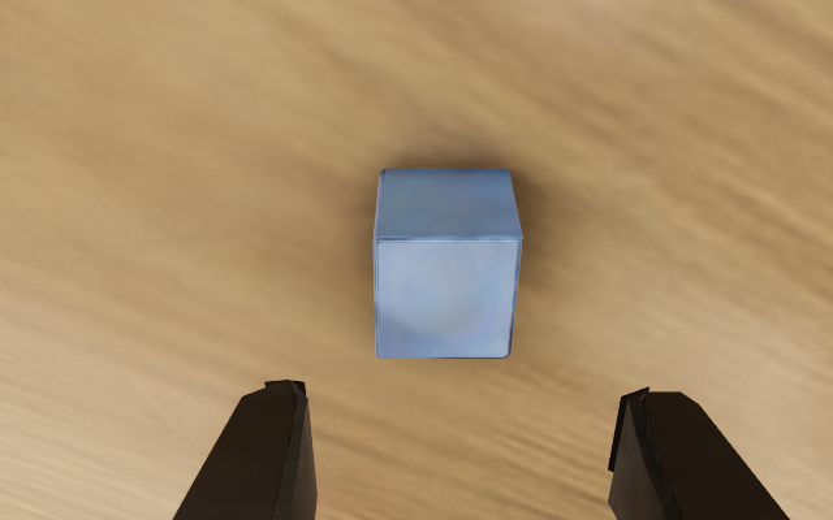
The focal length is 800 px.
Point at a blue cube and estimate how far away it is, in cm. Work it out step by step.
Position in the image: (422, 294)
Opposite edges: (448, 168), (448, 358)
Apparent size = 358 - 168 = 190 px
True size ≈ 4.0 cm
Depth = focal length * true size / apparent size = 800 * 4.0 / 190 = 16.8 cm
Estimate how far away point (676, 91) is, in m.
0.164
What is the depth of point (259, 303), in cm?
19.3
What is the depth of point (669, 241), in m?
0.184
